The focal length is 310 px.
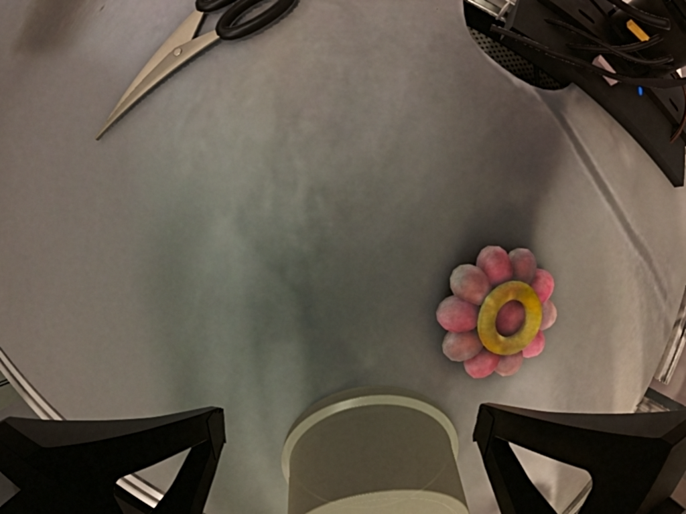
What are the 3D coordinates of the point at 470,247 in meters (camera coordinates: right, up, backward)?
(0.066, 0.005, -0.148)

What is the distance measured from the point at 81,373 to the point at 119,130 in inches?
6.82

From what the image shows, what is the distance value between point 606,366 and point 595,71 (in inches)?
7.84

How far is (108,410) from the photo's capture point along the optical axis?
0.156 metres

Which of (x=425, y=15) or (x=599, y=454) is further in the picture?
(x=425, y=15)

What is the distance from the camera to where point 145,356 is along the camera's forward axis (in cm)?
15.2

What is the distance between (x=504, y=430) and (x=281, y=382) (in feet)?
0.376

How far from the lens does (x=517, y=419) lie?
69mm

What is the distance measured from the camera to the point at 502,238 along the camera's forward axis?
0.148 m

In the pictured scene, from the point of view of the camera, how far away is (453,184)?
0.146 m

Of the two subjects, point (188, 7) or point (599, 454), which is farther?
point (188, 7)

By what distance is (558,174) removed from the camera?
14.5 centimetres

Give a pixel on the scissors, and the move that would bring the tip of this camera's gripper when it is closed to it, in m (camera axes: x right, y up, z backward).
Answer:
(171, 58), offset (-0.105, 0.179, -0.041)

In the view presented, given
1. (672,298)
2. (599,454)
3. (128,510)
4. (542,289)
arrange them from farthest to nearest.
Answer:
(128,510) > (672,298) > (542,289) > (599,454)

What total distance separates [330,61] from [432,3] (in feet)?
0.269

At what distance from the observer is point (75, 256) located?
0.149 meters

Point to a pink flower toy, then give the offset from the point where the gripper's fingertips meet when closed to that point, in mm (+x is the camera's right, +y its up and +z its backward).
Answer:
(502,296), offset (69, 43, -30)

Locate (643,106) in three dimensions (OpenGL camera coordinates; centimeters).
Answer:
(22.8, 11.5, -13.0)

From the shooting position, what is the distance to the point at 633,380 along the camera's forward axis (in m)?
0.154
